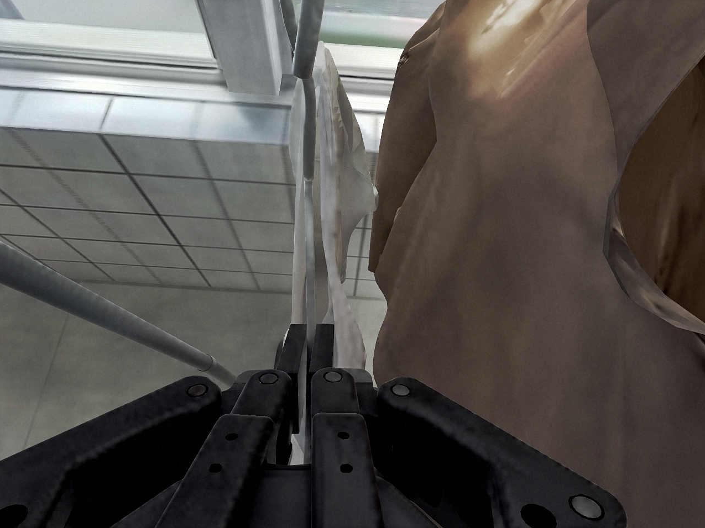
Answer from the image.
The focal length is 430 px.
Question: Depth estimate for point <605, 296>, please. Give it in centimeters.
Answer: 13.3 cm

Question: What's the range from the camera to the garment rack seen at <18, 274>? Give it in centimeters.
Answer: 26.9 cm

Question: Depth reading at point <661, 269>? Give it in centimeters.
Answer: 17.9 cm

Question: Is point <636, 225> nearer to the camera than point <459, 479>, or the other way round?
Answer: point <459, 479>

